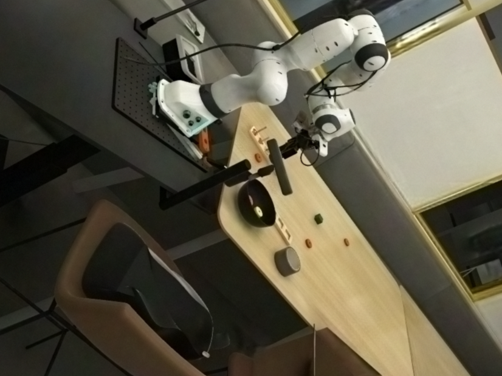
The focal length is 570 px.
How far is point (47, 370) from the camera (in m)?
1.936
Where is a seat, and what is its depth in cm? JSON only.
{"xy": [115, 342], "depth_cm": 131.7}
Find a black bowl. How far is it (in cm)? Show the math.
Location: (254, 192)
Opposite edges: (244, 183), (266, 227)
Size in pixels = √((266 - 244)² + (227 - 183)²) = 49 px
Real size ≈ 15.8 cm
Depth = focal length · real size / size in pixels = 570 · 15.8 / 49 = 183.8 cm
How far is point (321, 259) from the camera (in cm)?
231.0
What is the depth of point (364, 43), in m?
1.740
